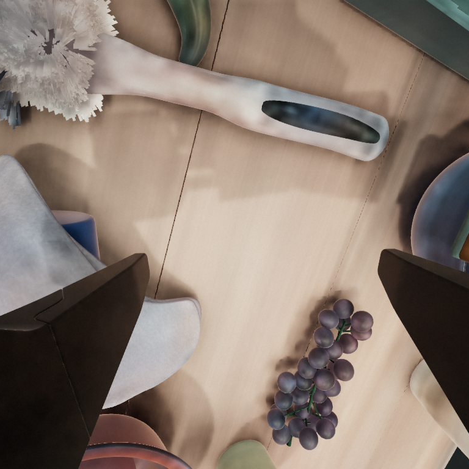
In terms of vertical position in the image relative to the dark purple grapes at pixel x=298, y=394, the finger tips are further up.
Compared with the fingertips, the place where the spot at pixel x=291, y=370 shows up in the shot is lower.
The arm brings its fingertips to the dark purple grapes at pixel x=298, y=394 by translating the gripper 0.05 metres right, 0.18 metres down and 0.09 metres forward.
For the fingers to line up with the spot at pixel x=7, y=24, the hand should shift 0.11 metres left.
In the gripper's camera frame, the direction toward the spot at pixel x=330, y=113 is up.
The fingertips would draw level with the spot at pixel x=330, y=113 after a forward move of 0.11 metres.
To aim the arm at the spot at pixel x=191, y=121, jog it 0.04 metres left and 0.04 metres up.
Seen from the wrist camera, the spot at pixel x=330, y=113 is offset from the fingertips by 0.05 metres right.
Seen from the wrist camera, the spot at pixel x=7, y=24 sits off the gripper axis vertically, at 0.09 metres up.
